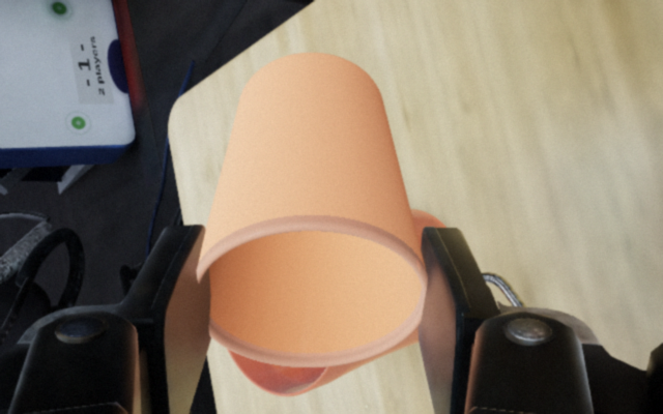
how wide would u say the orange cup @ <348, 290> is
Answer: Approximately 36 mm.
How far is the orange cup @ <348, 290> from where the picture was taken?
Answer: Approximately 147 mm.
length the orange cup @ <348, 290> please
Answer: Approximately 60 mm.
